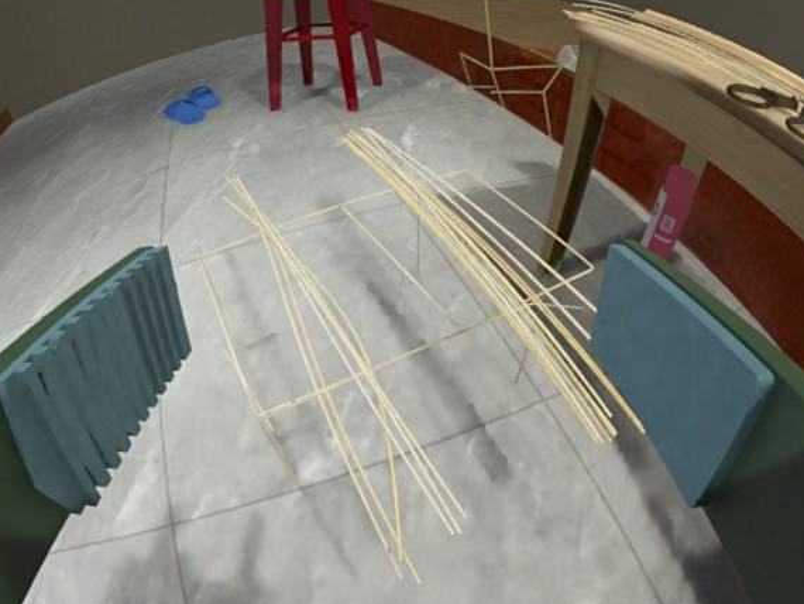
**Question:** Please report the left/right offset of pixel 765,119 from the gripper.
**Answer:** 0.344 meters to the right

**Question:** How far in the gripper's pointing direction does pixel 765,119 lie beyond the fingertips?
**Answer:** 0.259 meters

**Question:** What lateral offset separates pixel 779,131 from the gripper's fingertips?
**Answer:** 0.350 meters to the right

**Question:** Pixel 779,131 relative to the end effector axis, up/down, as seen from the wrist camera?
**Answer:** 0.072 meters up

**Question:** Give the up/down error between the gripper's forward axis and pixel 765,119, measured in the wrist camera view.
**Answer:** 0.080 meters up

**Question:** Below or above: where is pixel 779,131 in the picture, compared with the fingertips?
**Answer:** above

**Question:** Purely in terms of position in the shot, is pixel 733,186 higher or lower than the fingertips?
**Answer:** higher

